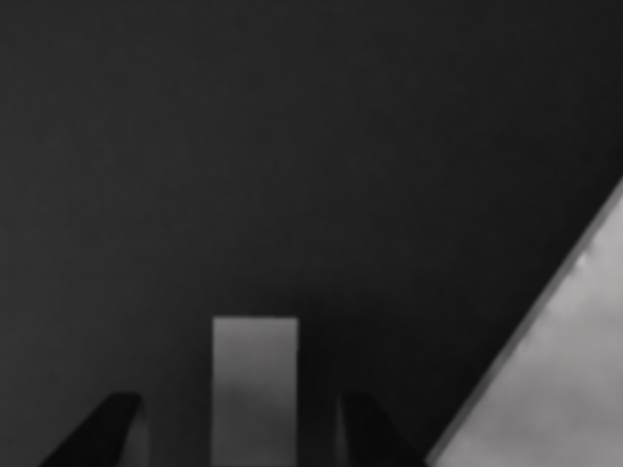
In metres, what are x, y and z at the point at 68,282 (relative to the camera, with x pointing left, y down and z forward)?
(0.043, 0.009, 0.129)

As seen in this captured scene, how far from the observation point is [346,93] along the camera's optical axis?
0.443 ft

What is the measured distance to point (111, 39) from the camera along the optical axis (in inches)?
5.28

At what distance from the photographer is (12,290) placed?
0.421 feet

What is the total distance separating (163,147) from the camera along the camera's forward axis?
132mm

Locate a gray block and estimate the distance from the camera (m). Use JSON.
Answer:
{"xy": [260, 344], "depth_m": 0.103}

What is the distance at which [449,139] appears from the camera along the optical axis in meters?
0.135

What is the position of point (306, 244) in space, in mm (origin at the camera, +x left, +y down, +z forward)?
(1, 2, 132)

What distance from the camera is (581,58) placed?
0.138 m

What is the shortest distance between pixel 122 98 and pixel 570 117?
8.1cm

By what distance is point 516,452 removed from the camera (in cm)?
12.3

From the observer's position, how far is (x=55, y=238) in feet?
0.425
